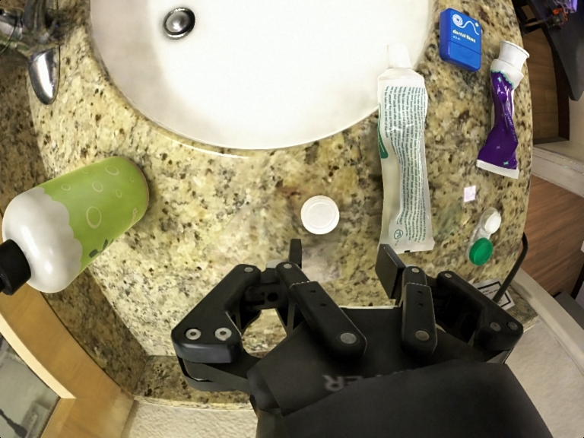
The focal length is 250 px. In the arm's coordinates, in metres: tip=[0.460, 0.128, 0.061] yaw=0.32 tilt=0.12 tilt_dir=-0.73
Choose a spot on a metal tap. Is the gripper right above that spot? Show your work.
Metal tap: at (44, 92)
Where the gripper would land: (329, 226)
Gap right in the picture ≈ -0.288 m
Gap up in the picture ≈ 0.135 m
Picture right, in the arm's axes = (cos(yaw), sin(yaw)) = (cos(0.32), sin(0.32)) = (0.949, 0.315)
Picture up, in the arm's axes = (-sin(yaw), cos(yaw)) = (-0.315, 0.949)
Move = gap right × picture right + gap up × picture up = -0.288 × (0.949, 0.315) + 0.135 × (-0.315, 0.949) = (-0.316, 0.037) m
Goal = tip + move = (0.460, 0.128) + (-0.316, 0.037) = (0.144, 0.165) m
Distance to move = √((-0.316)² + 0.037²) = 0.318 m
Lined up (within 0.02 m)? 0.318 ≥ 0.02, so no
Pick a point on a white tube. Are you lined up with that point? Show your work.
White tube: at (402, 202)
Where the gripper would land: (329, 226)
Gap right in the picture ≈ 0.050 m
Gap up in the picture ≈ 0.033 m
Picture right, in the arm's axes = (cos(yaw), sin(yaw)) = (cos(0.32), sin(0.32)) = (0.949, 0.315)
Picture up, in the arm's axes = (-sin(yaw), cos(yaw)) = (-0.315, 0.949)
Move = gap right × picture right + gap up × picture up = 0.050 × (0.949, 0.315) + 0.033 × (-0.315, 0.949) = (0.037, 0.047) m
Goal = tip + move = (0.460, 0.128) + (0.037, 0.047) = (0.497, 0.175) m
Distance to move = √(0.037² + 0.047²) = 0.060 m
Lined up (within 0.02 m)? 0.060 ≥ 0.02, so no
